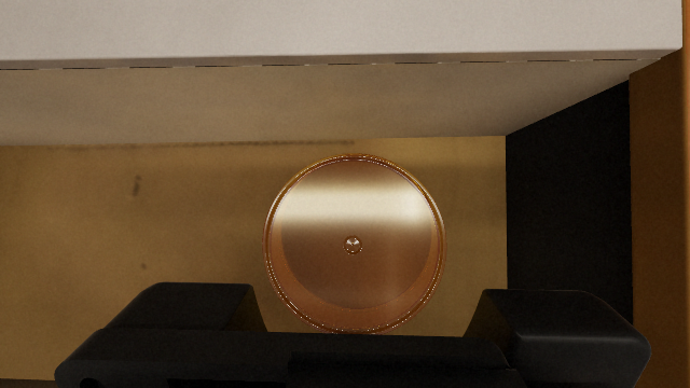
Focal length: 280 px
The range from the camera to point (x=349, y=53) is 7 cm.
Relative to the camera, point (x=619, y=107) sits at a depth of 9 cm.
From where the picture was taken, point (x=116, y=3) is about 8 cm away.
The estimated depth of point (x=302, y=12) from the camera is 7 cm.
